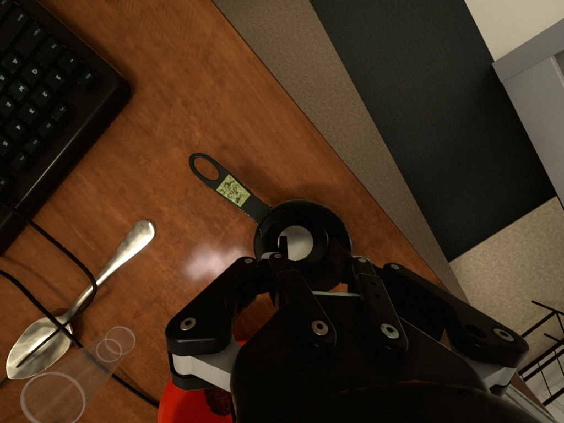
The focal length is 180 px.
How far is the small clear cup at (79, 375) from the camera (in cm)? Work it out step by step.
Real size ≈ 4.1 cm
Edge pixels: (68, 356), (94, 398)
Apparent size = sqrt((94 - 68)^2 + (398 - 356)^2) = 49 px
Depth = focal length * real size / apparent size = 180 * 4.1 / 49 = 15.1 cm
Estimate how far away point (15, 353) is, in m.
0.18
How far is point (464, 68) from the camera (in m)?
0.93
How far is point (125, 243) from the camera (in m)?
0.19
